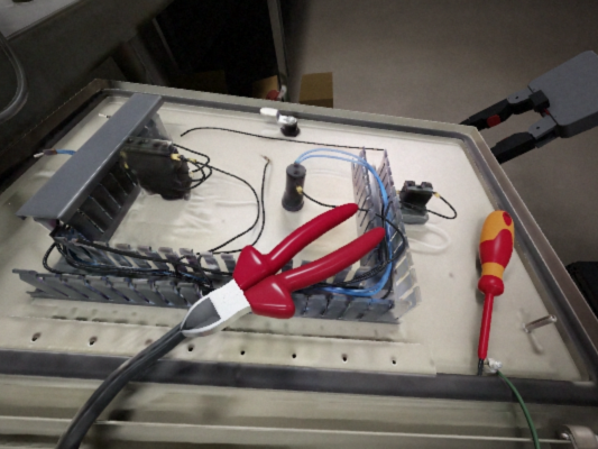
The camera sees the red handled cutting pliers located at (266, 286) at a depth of 15.2 centimetres.
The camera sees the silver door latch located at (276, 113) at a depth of 34.2 centimetres.
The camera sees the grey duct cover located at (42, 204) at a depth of 19.6 centimetres.
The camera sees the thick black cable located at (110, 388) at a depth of 15.2 centimetres.
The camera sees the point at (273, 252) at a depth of 17.1 centimetres.
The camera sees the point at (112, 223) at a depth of 24.2 centimetres.
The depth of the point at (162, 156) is 22.8 centimetres.
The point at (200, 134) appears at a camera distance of 34.4 centimetres.
